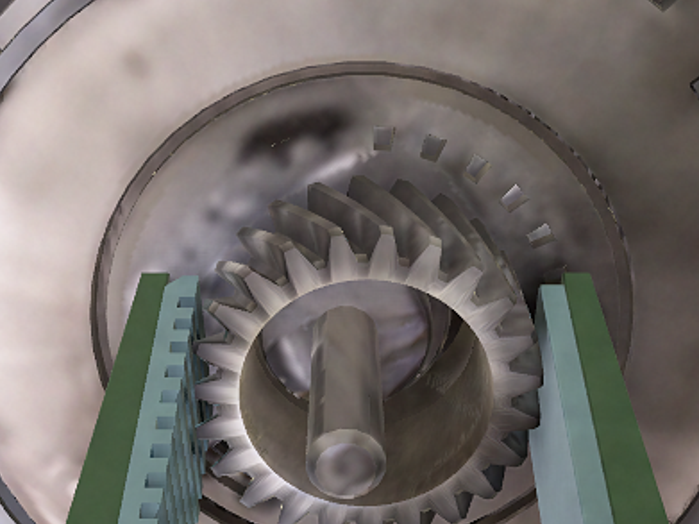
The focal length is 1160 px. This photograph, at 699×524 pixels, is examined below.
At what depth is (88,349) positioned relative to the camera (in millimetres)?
163

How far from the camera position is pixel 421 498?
15.0 centimetres

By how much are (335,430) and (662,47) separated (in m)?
0.064

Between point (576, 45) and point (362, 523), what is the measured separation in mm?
67

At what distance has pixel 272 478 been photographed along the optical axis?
5.84 inches

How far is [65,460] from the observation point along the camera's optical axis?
0.169m

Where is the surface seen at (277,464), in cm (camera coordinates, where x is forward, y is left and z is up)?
(15.0, 0.9, -2.6)

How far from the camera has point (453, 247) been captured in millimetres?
141

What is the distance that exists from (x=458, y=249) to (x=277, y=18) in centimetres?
3.7

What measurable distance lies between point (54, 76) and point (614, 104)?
0.072 meters

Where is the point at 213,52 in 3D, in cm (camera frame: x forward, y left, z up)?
(14.8, 1.7, 2.7)

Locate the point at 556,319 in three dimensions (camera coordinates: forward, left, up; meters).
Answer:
(0.142, -0.025, -0.007)

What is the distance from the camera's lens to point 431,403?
6.62 inches

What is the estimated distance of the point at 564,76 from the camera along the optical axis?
0.488ft

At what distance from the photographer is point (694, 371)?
0.164m

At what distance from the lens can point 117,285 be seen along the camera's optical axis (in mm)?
160
